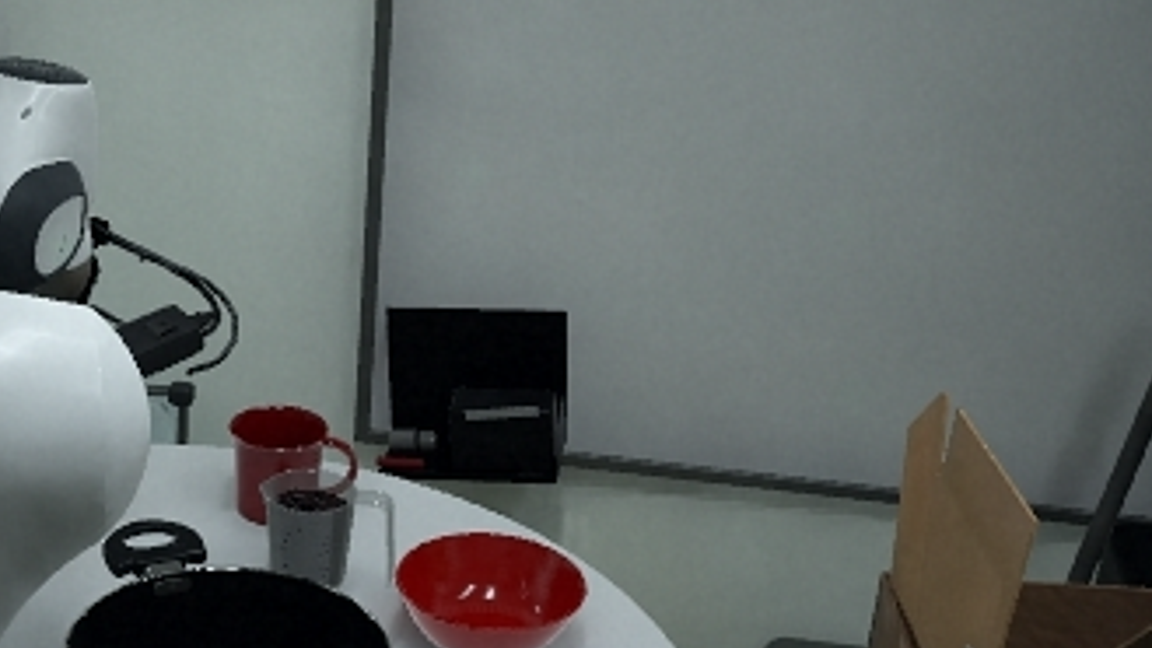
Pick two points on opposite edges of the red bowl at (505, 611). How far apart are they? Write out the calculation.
Real size ≈ 15.6 cm
Edges: (402, 598), (583, 598)
Size in pixels = 583 − 402 = 181 px
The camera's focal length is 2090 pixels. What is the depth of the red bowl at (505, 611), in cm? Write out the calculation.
Distance from the camera = focal length × real size ÷ size in pixels = 2090 × 15.6 ÷ 181 = 180.1 cm
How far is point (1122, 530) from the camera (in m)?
2.37
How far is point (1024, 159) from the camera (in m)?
2.22
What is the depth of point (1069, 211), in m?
2.23
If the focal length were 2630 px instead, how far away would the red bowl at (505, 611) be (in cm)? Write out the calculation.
Distance from the camera = focal length × real size ÷ size in pixels = 2630 × 15.6 ÷ 181 = 226.7 cm
